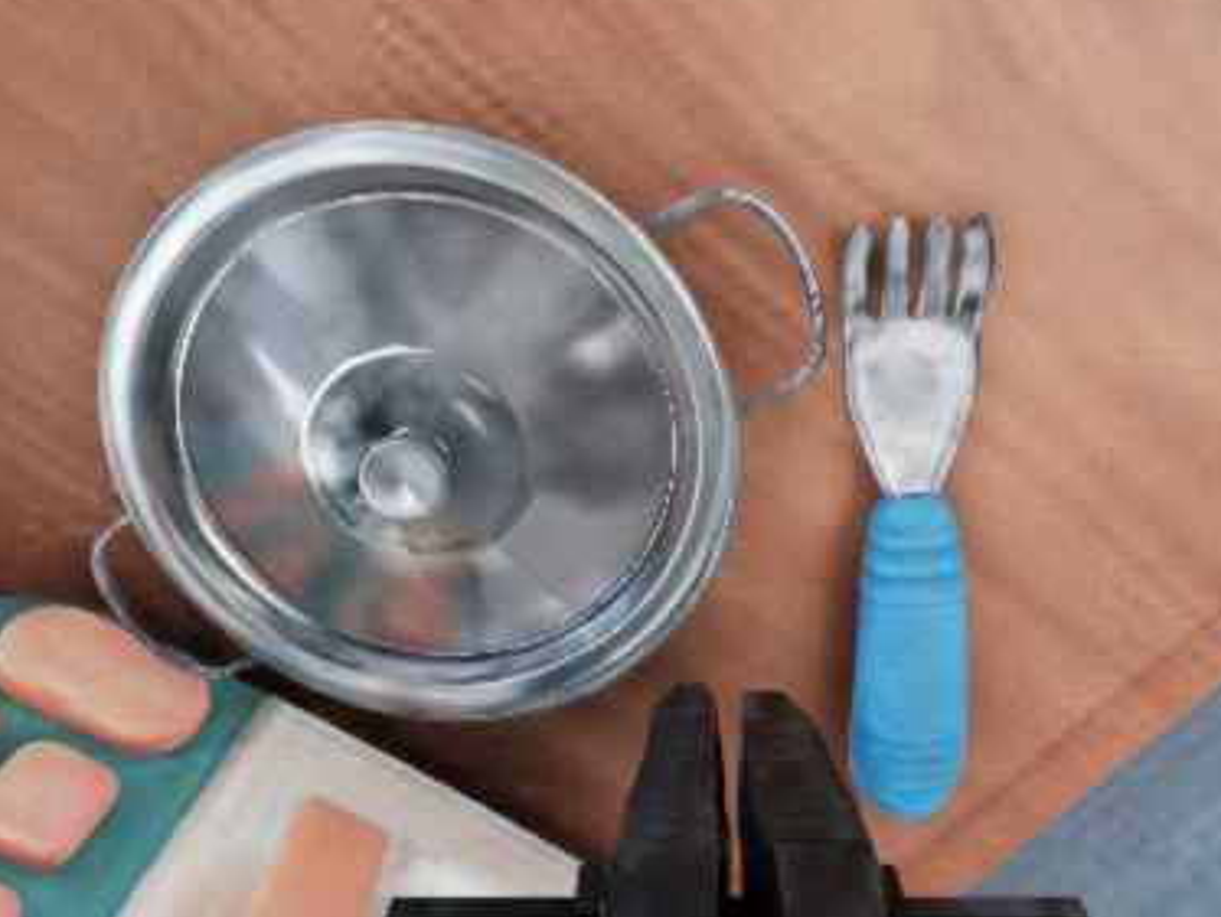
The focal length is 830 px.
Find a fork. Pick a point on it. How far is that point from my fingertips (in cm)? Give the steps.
Where the fingertips would meet: at (725, 738), depth ~ 15.7 cm
Fork: at (889, 380), depth ~ 15.7 cm
Ahead = object depth - fingertip depth = 15.7 - 15.7 = 0.0 cm
Right of the fingertips ~ 3.1 cm
Down from the fingertips ~ -6.8 cm
Distance = sqrt(ahead**2 + right**2 + down**2) = sqrt(0.0**2 + 3.1**2 + (-6.8)**2) = 7.5 cm
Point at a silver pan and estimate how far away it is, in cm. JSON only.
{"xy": [781, 230], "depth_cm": 12.5}
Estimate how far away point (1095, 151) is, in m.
0.15
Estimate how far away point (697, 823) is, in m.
0.12
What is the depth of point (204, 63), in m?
0.14
